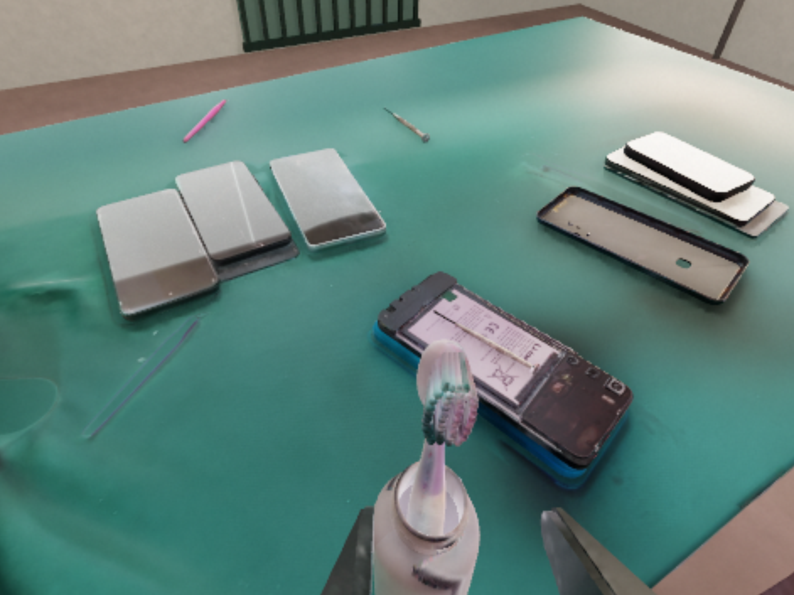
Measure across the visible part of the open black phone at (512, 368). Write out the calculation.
Actual size ≈ 14.6 cm
Endpoints: (421, 308), (610, 433)
Apparent size = √((610 − 421)² + (433 − 308)²) = 227 px
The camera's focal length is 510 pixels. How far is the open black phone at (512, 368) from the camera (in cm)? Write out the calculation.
Depth = focal length × actual size ÷ apparent size = 510 × 14.6 ÷ 227 = 32.8 cm
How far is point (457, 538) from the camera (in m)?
0.18
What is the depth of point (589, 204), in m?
0.51
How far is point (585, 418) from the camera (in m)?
0.31
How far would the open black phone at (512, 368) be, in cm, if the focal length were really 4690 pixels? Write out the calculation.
Depth = focal length × actual size ÷ apparent size = 4690 × 14.6 ÷ 227 = 301.6 cm
